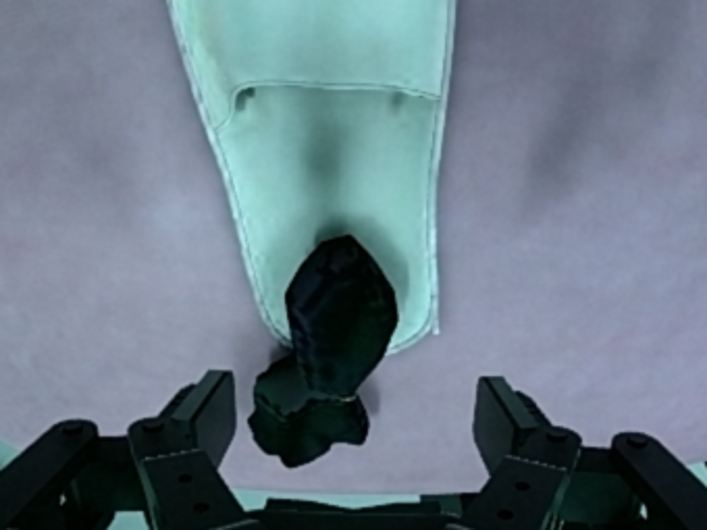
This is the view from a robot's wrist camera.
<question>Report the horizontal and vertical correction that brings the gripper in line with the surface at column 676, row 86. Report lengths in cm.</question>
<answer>right by 14.2 centimeters; up by 11.4 centimeters</answer>
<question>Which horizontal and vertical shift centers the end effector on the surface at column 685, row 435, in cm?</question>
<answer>right by 24.8 centimeters; down by 11.2 centimeters</answer>
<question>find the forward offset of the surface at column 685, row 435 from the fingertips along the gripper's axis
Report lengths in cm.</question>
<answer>about 14.2 centimeters</answer>
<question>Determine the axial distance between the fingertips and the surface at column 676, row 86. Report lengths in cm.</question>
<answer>about 5.0 centimeters</answer>
